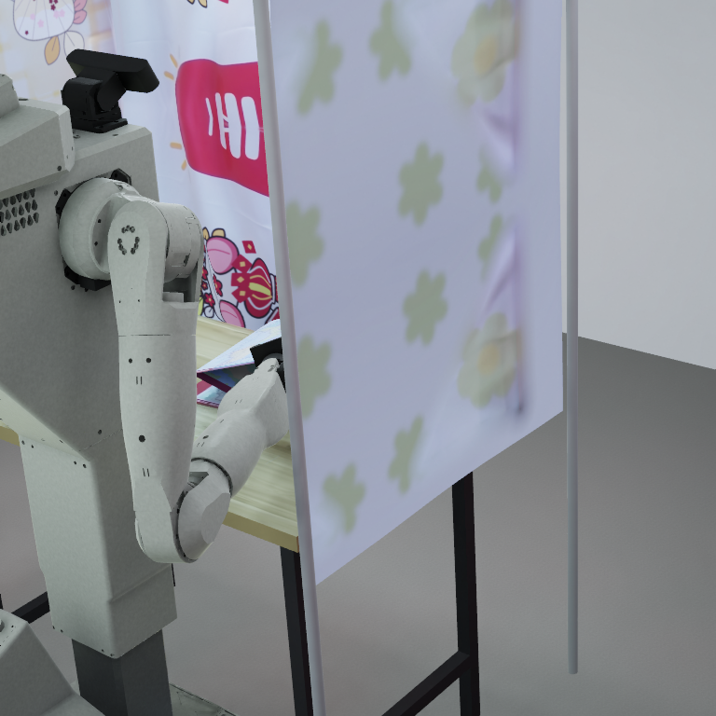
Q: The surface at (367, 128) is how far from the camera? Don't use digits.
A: two hundred forty-seven centimetres
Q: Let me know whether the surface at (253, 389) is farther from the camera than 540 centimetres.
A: no
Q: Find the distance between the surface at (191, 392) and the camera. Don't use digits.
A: two hundred thirty-two centimetres
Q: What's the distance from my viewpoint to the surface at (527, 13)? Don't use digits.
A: two hundred seventy-five centimetres
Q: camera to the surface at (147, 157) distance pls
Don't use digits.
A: two hundred forty-seven centimetres
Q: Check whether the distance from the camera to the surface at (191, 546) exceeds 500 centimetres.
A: no
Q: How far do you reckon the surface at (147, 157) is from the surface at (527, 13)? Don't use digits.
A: seventy-four centimetres
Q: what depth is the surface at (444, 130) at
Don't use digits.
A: two hundred sixty-four centimetres
